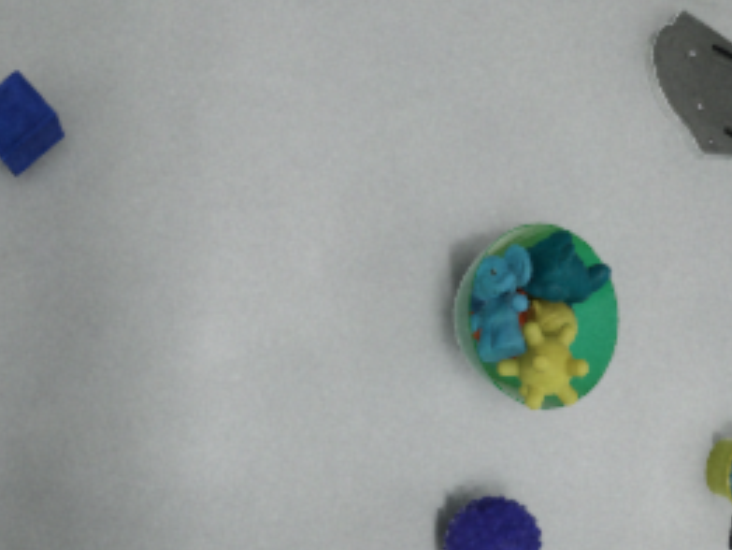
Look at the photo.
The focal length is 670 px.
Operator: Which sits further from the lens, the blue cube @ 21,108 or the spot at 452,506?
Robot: spot at 452,506
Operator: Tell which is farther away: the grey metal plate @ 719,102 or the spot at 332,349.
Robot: grey metal plate @ 719,102
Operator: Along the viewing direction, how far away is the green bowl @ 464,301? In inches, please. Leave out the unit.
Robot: 20.6
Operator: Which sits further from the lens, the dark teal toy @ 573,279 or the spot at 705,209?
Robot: spot at 705,209
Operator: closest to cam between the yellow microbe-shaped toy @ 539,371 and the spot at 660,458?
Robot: yellow microbe-shaped toy @ 539,371
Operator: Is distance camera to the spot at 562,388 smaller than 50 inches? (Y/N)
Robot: Y
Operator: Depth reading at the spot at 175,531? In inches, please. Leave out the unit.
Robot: 19.7
